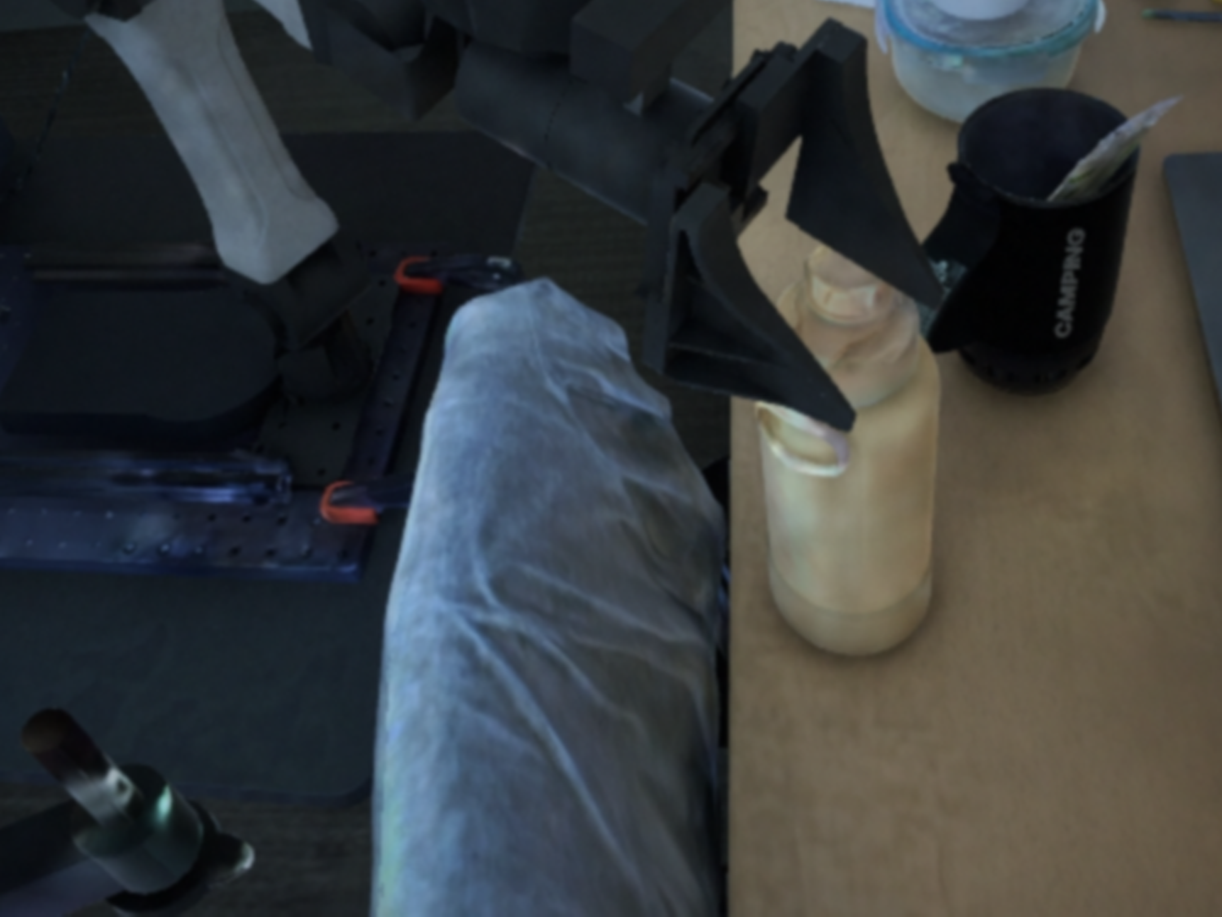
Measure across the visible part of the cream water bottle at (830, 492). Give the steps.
True size: about 8.7 cm
Edges: (765, 490), (933, 497)
Apparent size = sqrt((933 - 765)^2 + (497 - 490)^2) = 168 px
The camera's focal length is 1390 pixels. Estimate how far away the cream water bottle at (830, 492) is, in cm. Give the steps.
Depth = focal length * true size / apparent size = 1390 * 8.7 / 168 = 72.0 cm
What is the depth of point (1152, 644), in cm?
77.7
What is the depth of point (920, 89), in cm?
107.6
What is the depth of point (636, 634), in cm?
73.7
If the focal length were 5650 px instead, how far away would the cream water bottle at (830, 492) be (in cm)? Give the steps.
Depth = focal length * true size / apparent size = 5650 * 8.7 / 168 = 292.6 cm
